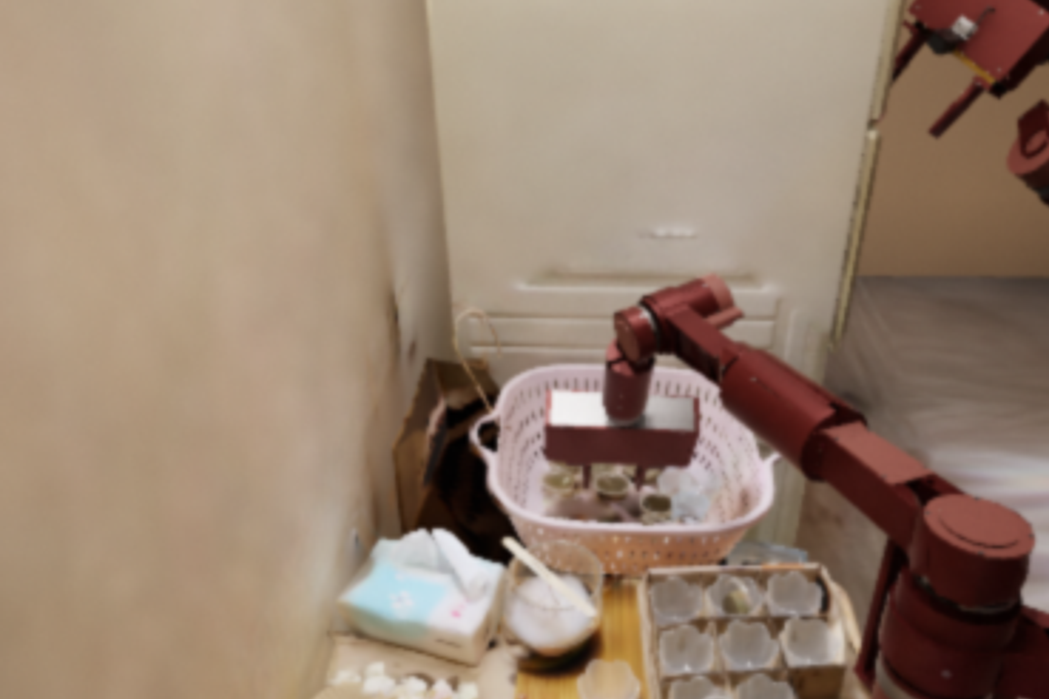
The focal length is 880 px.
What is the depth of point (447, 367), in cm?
112.7
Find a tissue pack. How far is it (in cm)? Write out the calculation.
Pixel: (379, 606)
Edge pixels: (408, 650), (439, 528)
Size in the image = sqrt((439 - 408)^2 + (650 - 528)^2) = 126 px
Physical size ≈ 12.0 cm
Distance = focal length * physical size / size in the image = 880 * 12.0 / 126 = 83.8 cm
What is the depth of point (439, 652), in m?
0.844
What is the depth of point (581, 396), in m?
0.921
